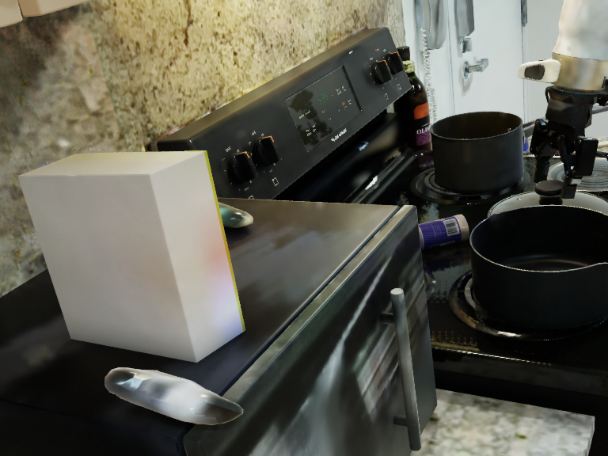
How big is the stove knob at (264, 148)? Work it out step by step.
Real size ~ 4.6 cm
Endpoints: (259, 137), (272, 164)
Apparent size = sqrt((272 - 259)**2 + (164 - 137)**2) = 30 px
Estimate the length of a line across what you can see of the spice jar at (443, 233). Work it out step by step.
Real size ~ 4.3 cm
Endpoints: (440, 219), (446, 244)
Apparent size = sqrt((446 - 440)**2 + (244 - 219)**2) = 26 px
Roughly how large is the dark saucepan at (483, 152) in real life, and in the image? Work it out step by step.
Real size ~ 17.0 cm
Endpoints: (432, 152), (523, 152)
Apparent size = 523 - 432 = 91 px
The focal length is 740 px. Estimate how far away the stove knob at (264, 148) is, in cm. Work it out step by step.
Distance = focal length * real size / apparent size = 740 * 4.6 / 30 = 113.5 cm
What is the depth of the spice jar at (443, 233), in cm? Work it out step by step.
Distance = focal length * real size / apparent size = 740 * 4.3 / 26 = 122.4 cm
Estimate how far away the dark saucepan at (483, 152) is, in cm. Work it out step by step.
Distance = focal length * real size / apparent size = 740 * 17.0 / 91 = 138.2 cm
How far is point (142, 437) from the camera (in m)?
0.547
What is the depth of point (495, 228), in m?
1.103
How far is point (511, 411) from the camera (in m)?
0.938
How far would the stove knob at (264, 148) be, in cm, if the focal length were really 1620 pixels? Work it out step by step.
Distance = focal length * real size / apparent size = 1620 * 4.6 / 30 = 248.4 cm
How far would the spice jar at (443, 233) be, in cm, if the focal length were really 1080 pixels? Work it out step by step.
Distance = focal length * real size / apparent size = 1080 * 4.3 / 26 = 178.6 cm
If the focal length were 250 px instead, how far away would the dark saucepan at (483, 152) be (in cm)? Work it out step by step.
Distance = focal length * real size / apparent size = 250 * 17.0 / 91 = 46.7 cm
